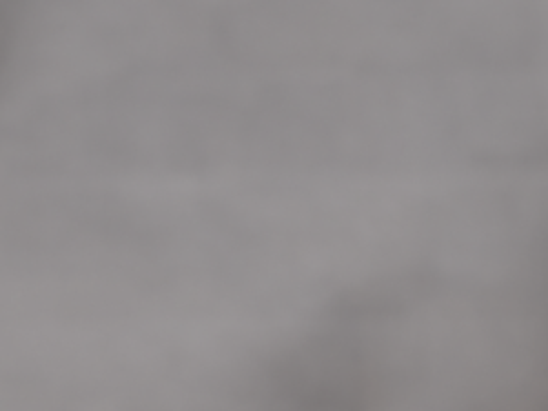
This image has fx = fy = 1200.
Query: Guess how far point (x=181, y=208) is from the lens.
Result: Roughly 162 mm.
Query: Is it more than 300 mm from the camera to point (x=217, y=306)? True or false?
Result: False.
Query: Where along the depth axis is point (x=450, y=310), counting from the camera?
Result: Roughly 168 mm.
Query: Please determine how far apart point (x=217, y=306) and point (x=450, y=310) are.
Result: Roughly 32 mm.
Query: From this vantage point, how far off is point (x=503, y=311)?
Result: Roughly 169 mm.
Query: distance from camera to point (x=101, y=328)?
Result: Roughly 166 mm.
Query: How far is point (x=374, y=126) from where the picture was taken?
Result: Roughly 160 mm.
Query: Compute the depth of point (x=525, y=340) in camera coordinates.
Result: Roughly 170 mm.
